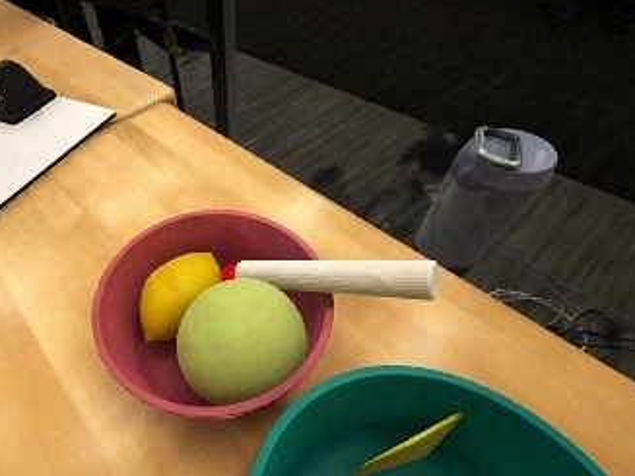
the green sphere near (226, 337) z-depth - 14.2 cm.
greater camera distance (the flask near (525, 170), the white marker near (288, 278)) - The flask.
depth at the surface at (189, 298) - 17.7 cm.
